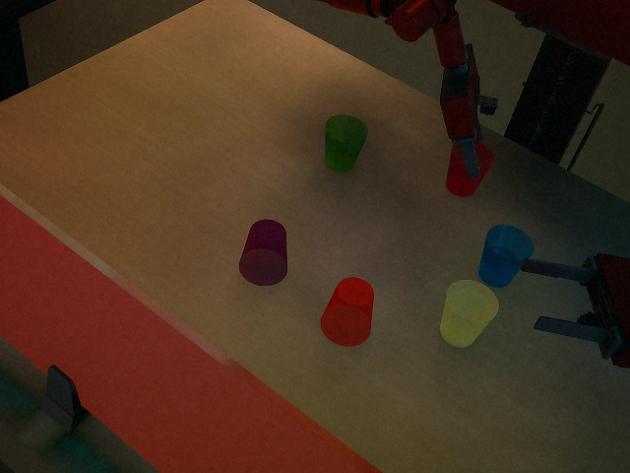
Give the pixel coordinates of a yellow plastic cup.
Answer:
(467, 297)

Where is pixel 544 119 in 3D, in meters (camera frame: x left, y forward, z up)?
(-0.512, 1.670, 0.260)

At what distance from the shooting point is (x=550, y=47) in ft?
5.184

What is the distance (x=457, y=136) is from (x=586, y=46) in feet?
0.941

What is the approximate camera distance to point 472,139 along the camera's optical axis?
47.72 inches

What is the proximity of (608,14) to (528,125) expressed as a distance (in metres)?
0.540

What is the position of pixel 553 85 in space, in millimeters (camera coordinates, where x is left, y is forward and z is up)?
(-524, 1646, 332)

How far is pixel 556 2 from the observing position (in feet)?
4.098

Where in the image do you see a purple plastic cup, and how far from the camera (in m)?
(258, 258), 1.122 m

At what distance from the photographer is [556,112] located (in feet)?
5.505

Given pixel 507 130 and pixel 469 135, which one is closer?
pixel 469 135

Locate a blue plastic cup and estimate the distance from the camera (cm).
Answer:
(500, 267), 117.7 cm

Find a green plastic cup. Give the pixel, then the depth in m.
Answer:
(349, 138), 1.374 m

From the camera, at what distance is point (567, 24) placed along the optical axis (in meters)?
1.258

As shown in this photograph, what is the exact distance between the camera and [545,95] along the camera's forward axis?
65.41 inches

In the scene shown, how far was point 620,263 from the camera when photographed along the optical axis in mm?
1034

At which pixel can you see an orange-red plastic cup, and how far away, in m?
(346, 310), 1.056 m

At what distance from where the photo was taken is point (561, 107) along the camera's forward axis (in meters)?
1.664

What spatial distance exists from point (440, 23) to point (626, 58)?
0.333m

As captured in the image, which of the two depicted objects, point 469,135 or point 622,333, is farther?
point 469,135

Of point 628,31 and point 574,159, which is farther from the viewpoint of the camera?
point 574,159

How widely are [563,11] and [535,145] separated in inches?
21.26
